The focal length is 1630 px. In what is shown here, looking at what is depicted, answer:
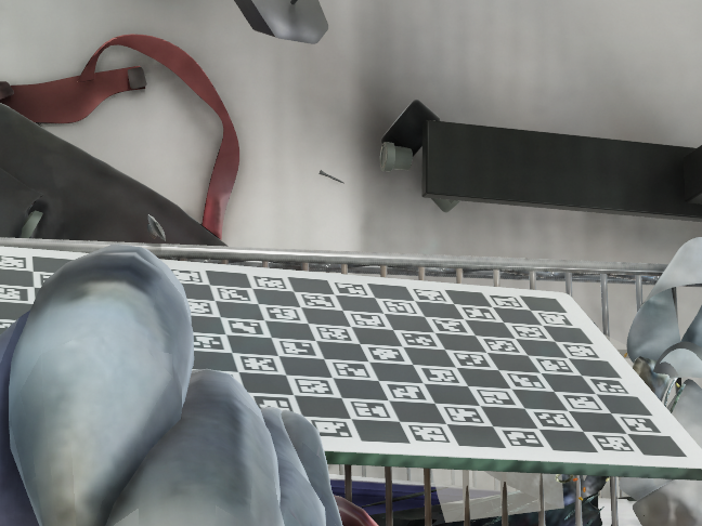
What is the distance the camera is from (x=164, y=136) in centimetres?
155.4

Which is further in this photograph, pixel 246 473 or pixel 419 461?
pixel 419 461

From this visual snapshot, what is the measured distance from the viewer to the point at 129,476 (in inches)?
15.62

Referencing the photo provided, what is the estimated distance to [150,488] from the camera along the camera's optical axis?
0.385 metres

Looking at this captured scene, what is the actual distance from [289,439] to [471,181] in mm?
1022

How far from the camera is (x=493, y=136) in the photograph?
1557 mm

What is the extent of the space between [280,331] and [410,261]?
0.118 metres

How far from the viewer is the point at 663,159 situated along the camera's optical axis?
1.596 metres

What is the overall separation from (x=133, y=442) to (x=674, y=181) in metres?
1.256

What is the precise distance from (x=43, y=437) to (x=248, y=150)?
1.185m

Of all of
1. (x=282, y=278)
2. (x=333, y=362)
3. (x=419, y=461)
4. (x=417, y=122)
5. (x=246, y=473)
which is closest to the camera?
(x=246, y=473)

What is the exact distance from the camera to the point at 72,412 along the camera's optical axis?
0.397 metres

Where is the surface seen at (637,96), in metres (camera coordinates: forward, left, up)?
(1.687, -0.298, 0.173)

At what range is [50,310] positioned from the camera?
43.0 centimetres

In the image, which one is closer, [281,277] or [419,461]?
[419,461]

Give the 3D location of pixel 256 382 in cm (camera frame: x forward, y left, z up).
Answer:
(67.1, 3.9, -4.9)

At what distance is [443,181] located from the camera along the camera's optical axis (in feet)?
5.033
